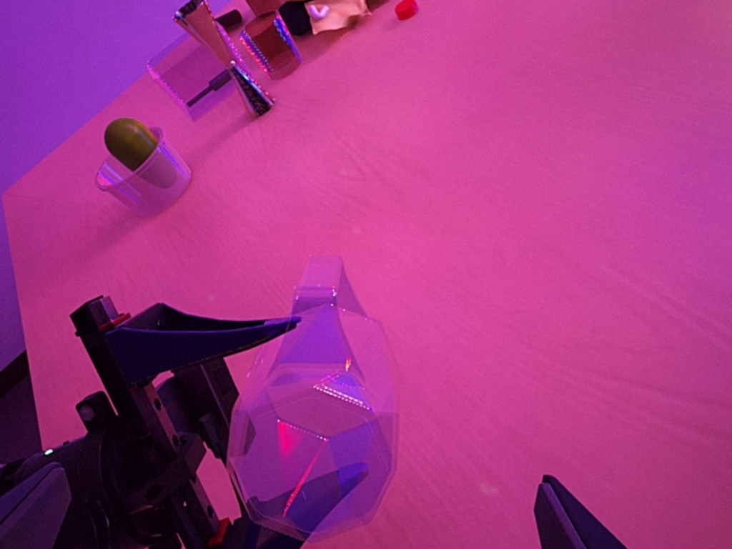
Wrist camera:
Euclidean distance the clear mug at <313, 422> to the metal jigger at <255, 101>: 646 millimeters
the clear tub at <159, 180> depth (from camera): 710 millimeters
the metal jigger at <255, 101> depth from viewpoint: 760 millimeters
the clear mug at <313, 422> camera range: 201 millimeters
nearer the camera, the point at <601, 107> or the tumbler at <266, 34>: the point at <601, 107>
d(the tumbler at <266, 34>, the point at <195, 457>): 655 millimeters
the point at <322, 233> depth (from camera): 553 millimeters
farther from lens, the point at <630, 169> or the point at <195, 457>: the point at <630, 169>
